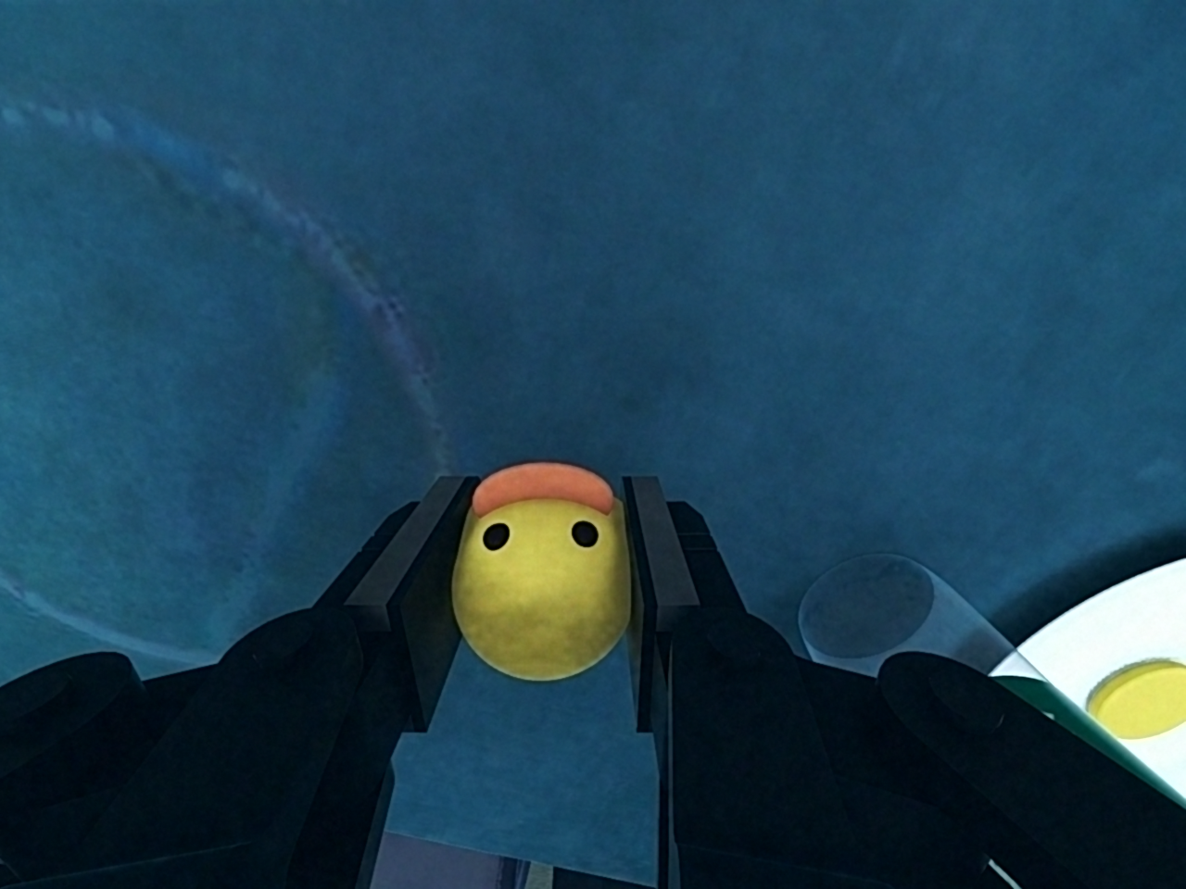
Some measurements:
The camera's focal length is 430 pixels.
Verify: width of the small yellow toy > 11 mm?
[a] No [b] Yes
[b] Yes
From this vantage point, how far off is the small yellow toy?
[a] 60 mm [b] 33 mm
[a] 60 mm
